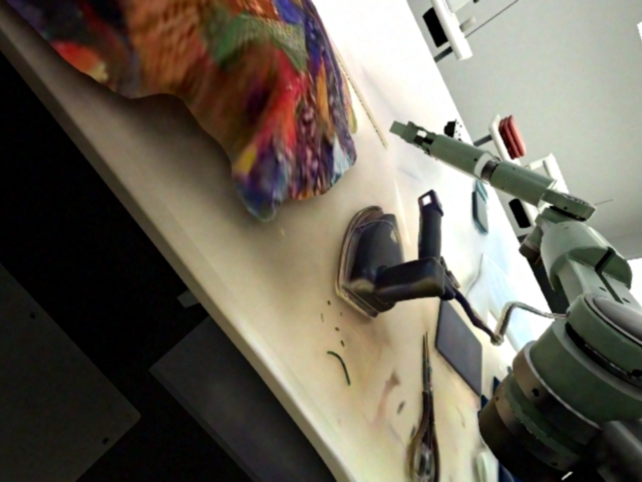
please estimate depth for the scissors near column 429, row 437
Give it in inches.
18.5 inches.
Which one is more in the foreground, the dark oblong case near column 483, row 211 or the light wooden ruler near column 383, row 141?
The light wooden ruler.
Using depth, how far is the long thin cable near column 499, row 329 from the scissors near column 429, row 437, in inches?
7.8 inches.
